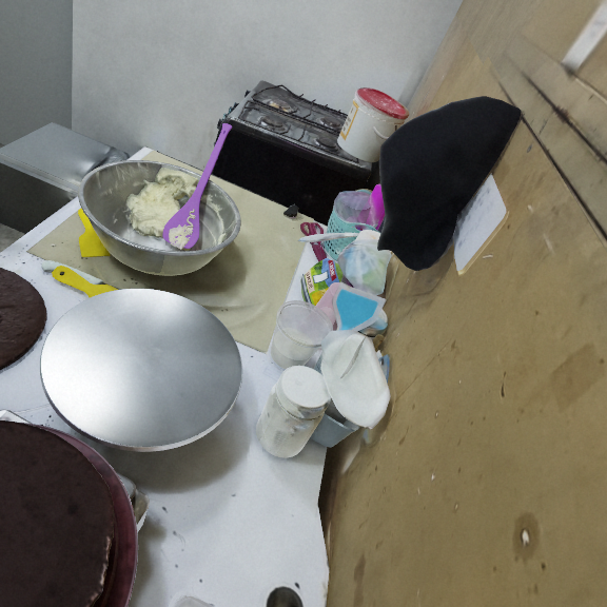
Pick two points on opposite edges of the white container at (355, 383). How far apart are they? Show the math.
Actual size ≈ 16.5 cm
Endpoints: (352, 329), (359, 426)
Apparent size = √((359 − 352)² + (426 − 329)²) = 97 px
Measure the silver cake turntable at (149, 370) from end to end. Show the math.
Actual size ≈ 29.7 cm
Endpoints: (40, 370), (242, 370)
Apparent size = 242 − 40 = 202 px
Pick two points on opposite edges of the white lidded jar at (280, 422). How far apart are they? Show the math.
Actual size ≈ 9.0 cm
Endpoints: (262, 412), (308, 439)
Apparent size = √((308 − 262)² + (439 − 412)²) = 53 px
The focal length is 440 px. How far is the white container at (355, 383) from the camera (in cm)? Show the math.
Depth = focal length × actual size / apparent size = 440 × 16.5 / 97 = 74.8 cm
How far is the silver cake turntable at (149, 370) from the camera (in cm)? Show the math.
Depth = focal length × actual size / apparent size = 440 × 29.7 / 202 = 64.7 cm
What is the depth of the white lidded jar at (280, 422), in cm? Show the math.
Depth = focal length × actual size / apparent size = 440 × 9.0 / 53 = 74.7 cm
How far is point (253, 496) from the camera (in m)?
0.716
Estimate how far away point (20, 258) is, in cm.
91.2
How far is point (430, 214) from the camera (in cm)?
72.2
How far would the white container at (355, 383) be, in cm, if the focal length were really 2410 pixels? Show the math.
Depth = focal length × actual size / apparent size = 2410 × 16.5 / 97 = 409.9 cm
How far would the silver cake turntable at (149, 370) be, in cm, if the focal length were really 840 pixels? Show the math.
Depth = focal length × actual size / apparent size = 840 × 29.7 / 202 = 123.5 cm
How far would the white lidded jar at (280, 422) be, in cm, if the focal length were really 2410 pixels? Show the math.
Depth = focal length × actual size / apparent size = 2410 × 9.0 / 53 = 409.2 cm
